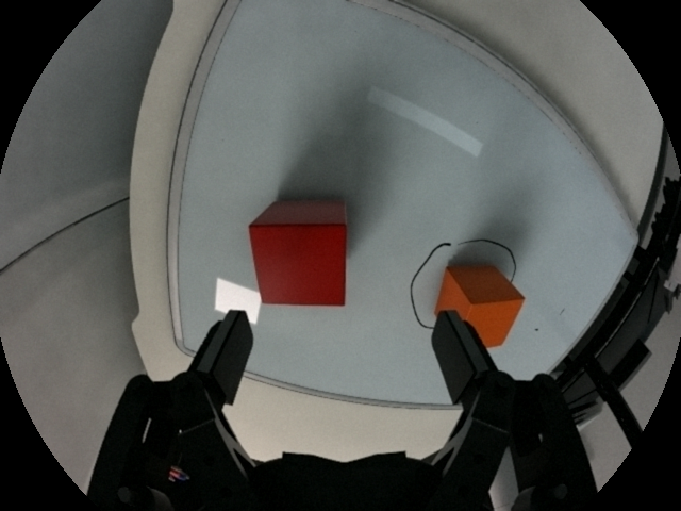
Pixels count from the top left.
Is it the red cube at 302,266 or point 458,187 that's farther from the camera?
Point 458,187
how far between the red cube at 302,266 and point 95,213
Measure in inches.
Approximately 11.8 inches
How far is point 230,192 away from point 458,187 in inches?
Approximately 6.4 inches
